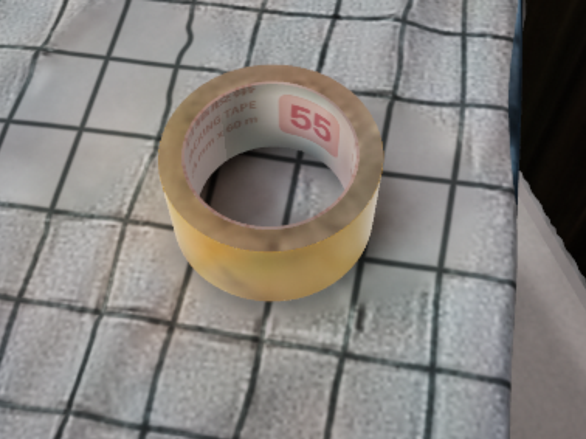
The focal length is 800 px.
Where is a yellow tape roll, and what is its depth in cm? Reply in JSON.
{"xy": [227, 247], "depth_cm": 31.4}
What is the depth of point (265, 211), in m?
0.378
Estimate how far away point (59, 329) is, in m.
0.353
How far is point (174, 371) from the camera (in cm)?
34.1
